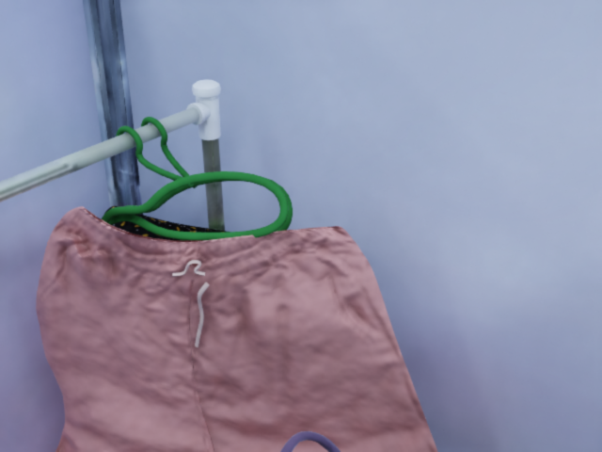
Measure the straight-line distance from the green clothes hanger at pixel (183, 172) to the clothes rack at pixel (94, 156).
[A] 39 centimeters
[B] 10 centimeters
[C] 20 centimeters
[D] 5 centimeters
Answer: [B] 10 centimeters
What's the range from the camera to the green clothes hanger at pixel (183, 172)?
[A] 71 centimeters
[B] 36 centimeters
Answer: [A] 71 centimeters
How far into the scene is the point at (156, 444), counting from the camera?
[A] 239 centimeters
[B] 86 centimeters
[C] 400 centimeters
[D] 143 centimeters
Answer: [B] 86 centimeters
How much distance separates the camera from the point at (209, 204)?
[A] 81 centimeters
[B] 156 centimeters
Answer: [A] 81 centimeters
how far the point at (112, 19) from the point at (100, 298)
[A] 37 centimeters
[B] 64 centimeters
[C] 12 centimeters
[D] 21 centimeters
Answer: [A] 37 centimeters
